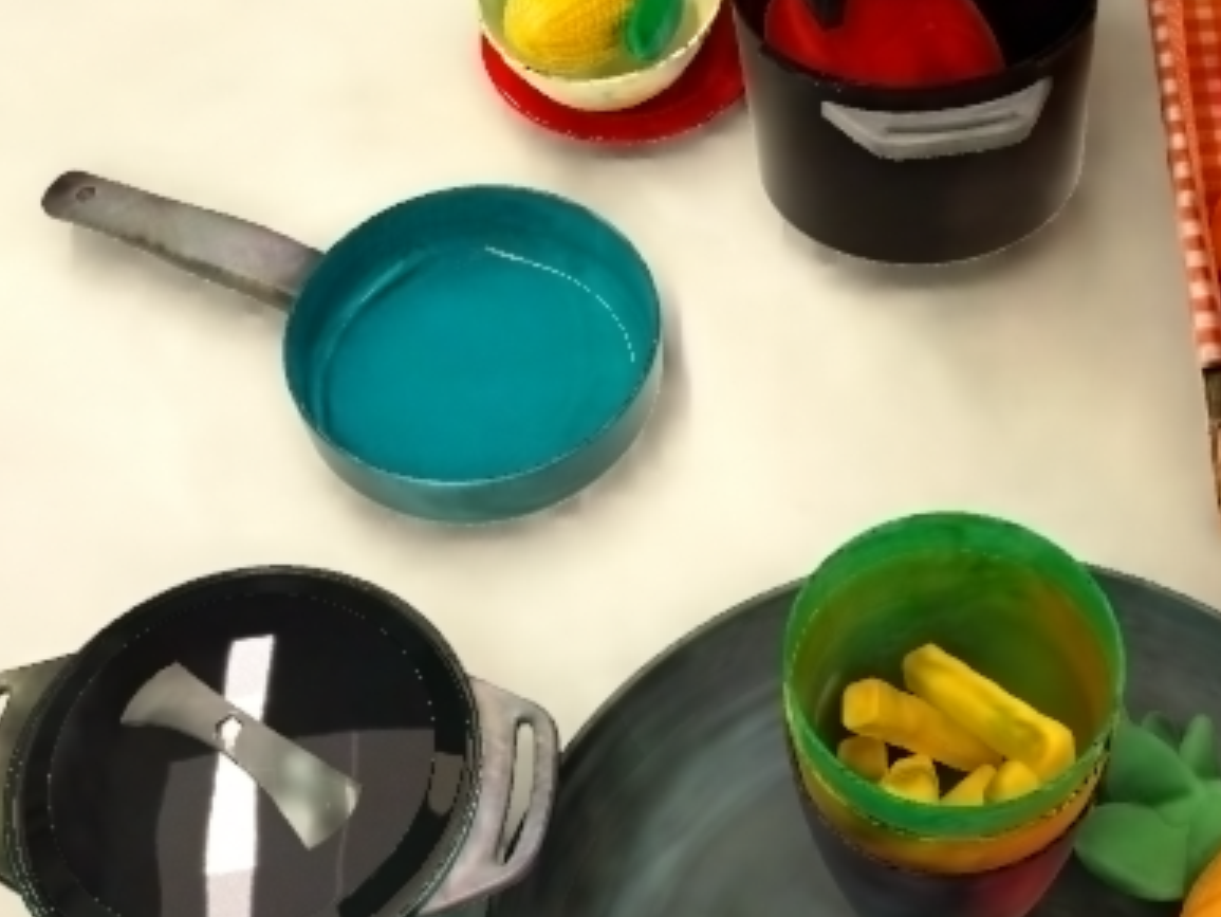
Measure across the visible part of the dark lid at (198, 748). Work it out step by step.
True span ≈ 11.1 cm
Edge pixels: (15, 748), (482, 748)
Apparent span = 482 - 15 = 467 px
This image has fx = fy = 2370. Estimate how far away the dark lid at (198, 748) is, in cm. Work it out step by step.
Distance = focal length · true span / apparent span = 2370 · 11.1 / 467 = 56.3 cm
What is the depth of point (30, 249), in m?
0.771
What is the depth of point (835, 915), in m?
0.620
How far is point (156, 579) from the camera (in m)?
0.693
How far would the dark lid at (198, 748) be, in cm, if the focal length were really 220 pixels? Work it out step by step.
Distance = focal length · true span / apparent span = 220 · 11.1 / 467 = 5.2 cm
